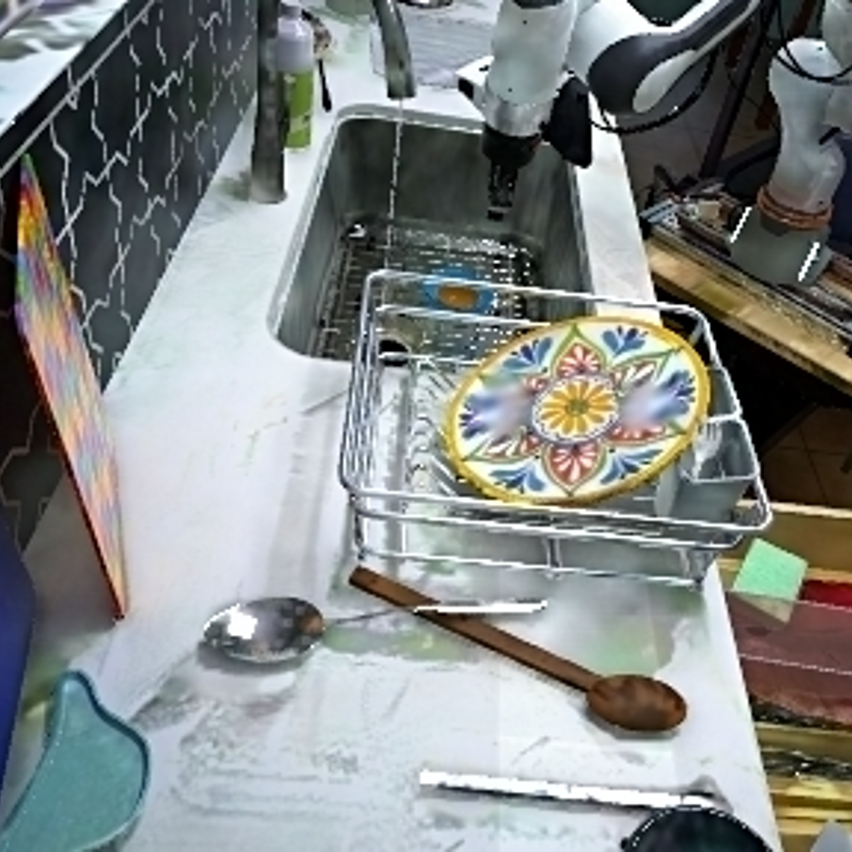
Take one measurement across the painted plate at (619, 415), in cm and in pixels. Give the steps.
Real size ≈ 26.3 cm
Opposite edges: (450, 454), (703, 369)
Size in the image = sqrt((703 - 450)^2 + (454 - 369)^2) = 267 px
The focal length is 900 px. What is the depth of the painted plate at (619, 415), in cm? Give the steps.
Depth = focal length * real size / size in the image = 900 * 26.3 / 267 = 88.7 cm
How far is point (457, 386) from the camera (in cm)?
100.1
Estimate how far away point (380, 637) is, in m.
0.779
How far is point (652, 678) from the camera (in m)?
0.772
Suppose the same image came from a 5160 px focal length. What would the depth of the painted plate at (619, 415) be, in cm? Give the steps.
Depth = focal length * real size / size in the image = 5160 * 26.3 / 267 = 508.3 cm
